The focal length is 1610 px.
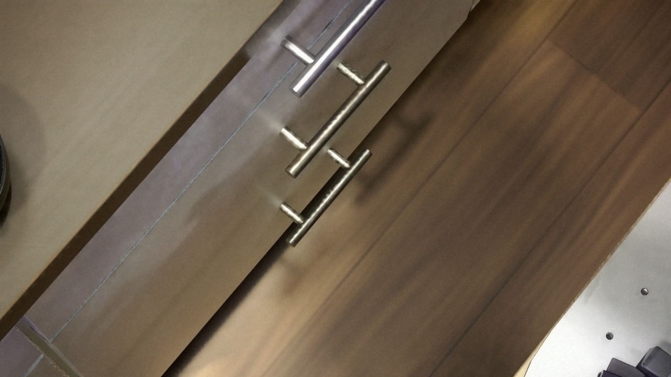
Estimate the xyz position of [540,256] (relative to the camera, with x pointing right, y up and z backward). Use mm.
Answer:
(247, -82, -1943)

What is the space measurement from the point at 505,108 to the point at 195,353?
1.587 ft

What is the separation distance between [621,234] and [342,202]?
0.34 metres

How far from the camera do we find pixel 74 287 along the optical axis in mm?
1121

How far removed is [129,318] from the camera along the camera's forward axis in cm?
136.9

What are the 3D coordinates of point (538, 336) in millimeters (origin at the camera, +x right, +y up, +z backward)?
(241, -176, -1920)

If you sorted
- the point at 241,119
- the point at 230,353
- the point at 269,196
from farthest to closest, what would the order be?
the point at 230,353 > the point at 269,196 > the point at 241,119

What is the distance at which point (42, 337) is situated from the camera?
1.20 m

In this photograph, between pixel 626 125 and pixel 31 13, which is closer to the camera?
pixel 31 13

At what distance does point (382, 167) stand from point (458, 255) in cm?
14.1

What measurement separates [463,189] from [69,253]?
101.2 cm

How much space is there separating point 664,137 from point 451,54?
28.2cm

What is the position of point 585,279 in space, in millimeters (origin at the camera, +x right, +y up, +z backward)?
(300, -110, -1938)

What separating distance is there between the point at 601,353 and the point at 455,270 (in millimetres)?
834

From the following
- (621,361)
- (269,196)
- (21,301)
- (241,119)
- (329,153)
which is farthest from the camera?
(329,153)

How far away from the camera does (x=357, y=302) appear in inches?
75.68

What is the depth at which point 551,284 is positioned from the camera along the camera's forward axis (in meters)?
1.94

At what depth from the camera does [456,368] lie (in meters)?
1.91

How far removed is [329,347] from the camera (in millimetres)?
1908

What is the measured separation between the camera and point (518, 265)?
6.364 feet

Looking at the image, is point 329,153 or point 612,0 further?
point 612,0

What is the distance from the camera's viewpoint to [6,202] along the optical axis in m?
0.99

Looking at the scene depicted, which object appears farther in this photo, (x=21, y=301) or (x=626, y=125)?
(x=626, y=125)
